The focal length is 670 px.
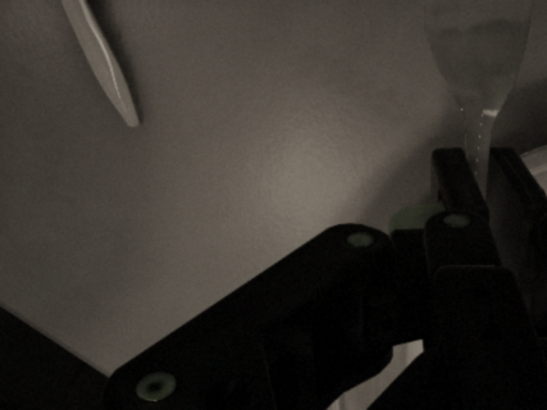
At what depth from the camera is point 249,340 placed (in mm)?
96

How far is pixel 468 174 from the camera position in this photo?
145 mm

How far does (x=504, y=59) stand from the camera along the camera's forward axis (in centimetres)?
15.3

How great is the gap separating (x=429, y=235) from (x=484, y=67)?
0.054 metres

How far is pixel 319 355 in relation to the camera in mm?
126

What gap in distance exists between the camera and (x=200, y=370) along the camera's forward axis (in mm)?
91

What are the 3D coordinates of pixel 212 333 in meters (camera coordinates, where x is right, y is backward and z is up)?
(-0.009, -0.098, -0.019)

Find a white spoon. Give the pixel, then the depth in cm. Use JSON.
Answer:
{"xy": [101, 63], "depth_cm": 23.6}

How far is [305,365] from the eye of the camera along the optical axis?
0.359 ft

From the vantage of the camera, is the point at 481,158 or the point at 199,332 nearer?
the point at 199,332

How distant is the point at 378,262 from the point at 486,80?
6.1cm

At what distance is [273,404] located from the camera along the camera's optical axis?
8.5 centimetres

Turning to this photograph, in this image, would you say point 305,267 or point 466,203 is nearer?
point 305,267

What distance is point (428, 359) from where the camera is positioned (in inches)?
3.68

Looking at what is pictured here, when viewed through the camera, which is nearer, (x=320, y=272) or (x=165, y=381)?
(x=165, y=381)

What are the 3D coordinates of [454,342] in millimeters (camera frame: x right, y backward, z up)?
(23, -86, -18)

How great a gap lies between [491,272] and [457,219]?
0.024m
